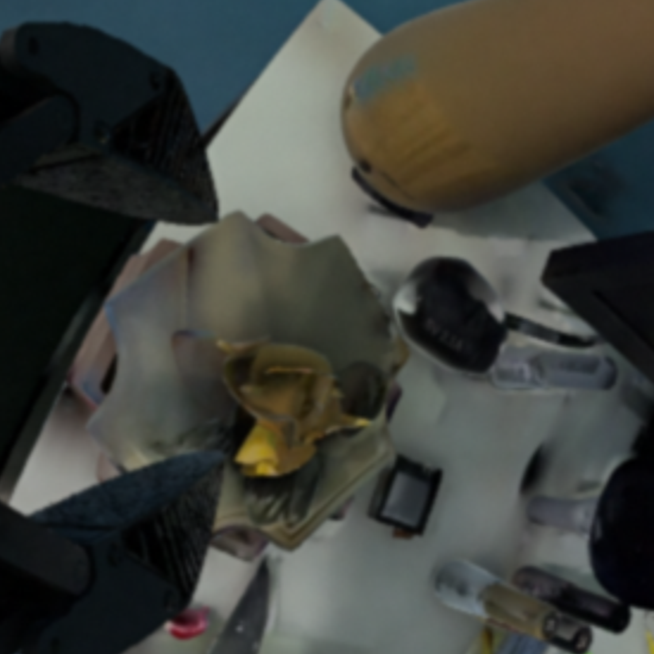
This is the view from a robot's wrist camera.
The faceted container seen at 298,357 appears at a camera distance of twenty-six centimetres.
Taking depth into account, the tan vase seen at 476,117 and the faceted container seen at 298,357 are thirteen centimetres apart.
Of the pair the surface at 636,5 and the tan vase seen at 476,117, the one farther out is the tan vase seen at 476,117.
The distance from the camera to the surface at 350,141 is thirty-six centimetres.
